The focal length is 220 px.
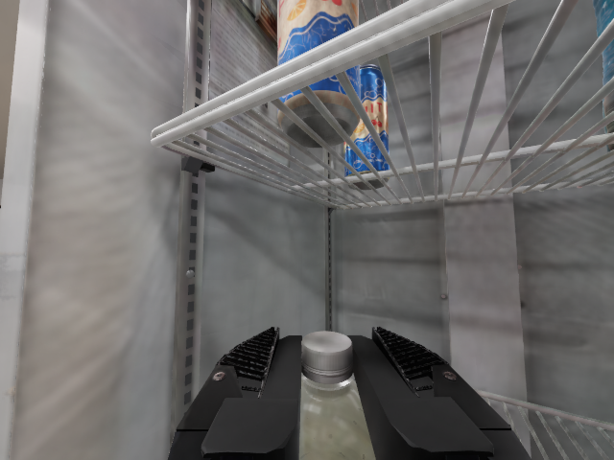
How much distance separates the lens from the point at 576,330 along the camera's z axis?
0.292 metres

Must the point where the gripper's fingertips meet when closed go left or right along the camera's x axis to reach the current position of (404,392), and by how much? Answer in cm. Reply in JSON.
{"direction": "right", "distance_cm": 2.5}

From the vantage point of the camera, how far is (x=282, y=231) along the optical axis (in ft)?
0.990

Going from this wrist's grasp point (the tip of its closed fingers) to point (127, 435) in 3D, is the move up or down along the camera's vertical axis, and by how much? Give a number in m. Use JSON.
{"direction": "down", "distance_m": 0.062}

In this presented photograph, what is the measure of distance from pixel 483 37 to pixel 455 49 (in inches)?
1.40

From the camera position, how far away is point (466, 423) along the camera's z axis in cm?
7.0

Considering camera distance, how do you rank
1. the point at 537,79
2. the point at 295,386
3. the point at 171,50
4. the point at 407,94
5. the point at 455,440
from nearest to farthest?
1. the point at 455,440
2. the point at 295,386
3. the point at 171,50
4. the point at 537,79
5. the point at 407,94

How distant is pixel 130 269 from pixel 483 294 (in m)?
0.416

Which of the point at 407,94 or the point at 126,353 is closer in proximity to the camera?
the point at 126,353

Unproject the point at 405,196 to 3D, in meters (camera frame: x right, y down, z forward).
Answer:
(0.177, -0.060, 0.404)

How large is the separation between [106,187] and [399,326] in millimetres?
434

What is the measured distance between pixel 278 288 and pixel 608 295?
413 mm

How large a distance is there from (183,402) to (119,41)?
26.1 cm

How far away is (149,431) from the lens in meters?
0.157

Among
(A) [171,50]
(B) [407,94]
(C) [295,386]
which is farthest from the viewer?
(B) [407,94]

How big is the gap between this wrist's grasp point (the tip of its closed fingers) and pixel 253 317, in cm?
12.7

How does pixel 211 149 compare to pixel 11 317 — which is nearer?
pixel 11 317

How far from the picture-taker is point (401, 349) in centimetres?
11.3

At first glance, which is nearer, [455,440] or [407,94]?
[455,440]

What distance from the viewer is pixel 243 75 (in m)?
0.246

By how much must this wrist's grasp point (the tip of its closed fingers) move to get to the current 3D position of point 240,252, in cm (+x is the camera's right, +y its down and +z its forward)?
(-8.1, -4.9, 8.9)

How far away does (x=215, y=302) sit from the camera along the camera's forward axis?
207mm

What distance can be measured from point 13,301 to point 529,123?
1.816ft

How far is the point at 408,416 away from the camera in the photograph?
0.072 m

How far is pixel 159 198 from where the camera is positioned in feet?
0.552

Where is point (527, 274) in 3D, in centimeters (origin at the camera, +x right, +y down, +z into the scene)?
(31.2, 6.3, 31.8)

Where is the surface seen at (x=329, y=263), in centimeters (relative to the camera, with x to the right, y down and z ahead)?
(4.2, 6.1, 41.5)
